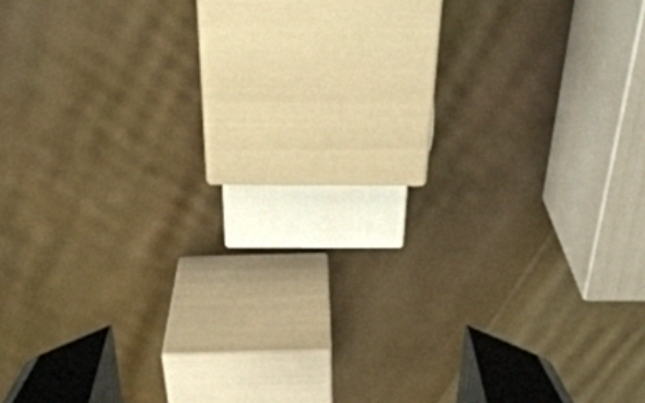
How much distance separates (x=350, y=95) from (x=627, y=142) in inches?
1.73

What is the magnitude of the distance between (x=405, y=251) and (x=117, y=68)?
0.063m

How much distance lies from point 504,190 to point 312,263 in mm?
37

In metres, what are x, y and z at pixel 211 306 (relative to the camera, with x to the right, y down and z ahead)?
(-0.019, 0.018, 0.168)

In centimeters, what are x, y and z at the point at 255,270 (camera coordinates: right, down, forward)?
(-1.2, 1.3, 17.6)

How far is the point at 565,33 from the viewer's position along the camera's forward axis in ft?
0.519

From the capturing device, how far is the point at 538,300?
7.41 inches

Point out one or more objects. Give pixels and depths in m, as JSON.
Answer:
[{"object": "wooden block", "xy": [227, 387], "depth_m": 0.161}]

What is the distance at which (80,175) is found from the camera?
171 mm

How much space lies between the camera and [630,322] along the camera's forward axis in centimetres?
19.2

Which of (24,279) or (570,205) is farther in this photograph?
(24,279)

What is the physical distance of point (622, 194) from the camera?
0.139 m

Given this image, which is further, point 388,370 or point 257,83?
point 388,370

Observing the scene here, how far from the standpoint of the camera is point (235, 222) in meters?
0.159

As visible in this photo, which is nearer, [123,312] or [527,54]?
[527,54]

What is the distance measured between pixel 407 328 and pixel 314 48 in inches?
3.62

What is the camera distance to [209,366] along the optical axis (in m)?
0.159

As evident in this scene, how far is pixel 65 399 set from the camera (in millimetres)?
108
